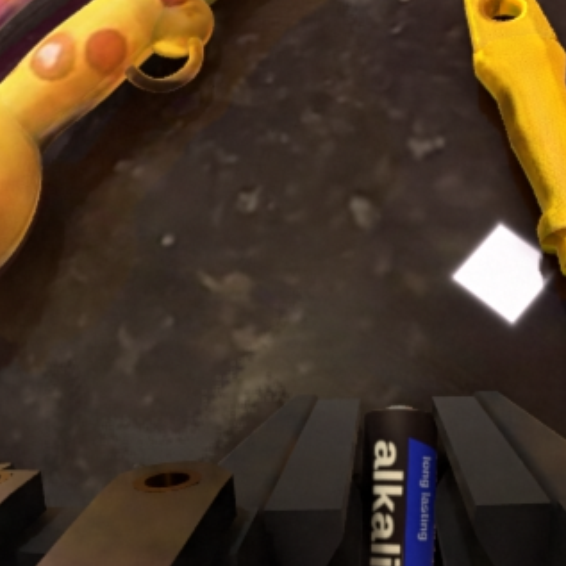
Say the depth of the yellow screwdriver @ (552, 170).
=> Approximately 0.115 meters.
What's the camera's distance to the point at (124, 9)?
=> It's roughly 0.160 meters from the lens.
How much is the distance from the point at (33, 147) to the yellow screwdriver @ (552, 170)?
=> Estimated: 0.131 meters.
Looking at this photo, is the point at (33, 147) or the point at (6, 15) farther from where the picture was taken?
=> I'd go with the point at (6, 15).
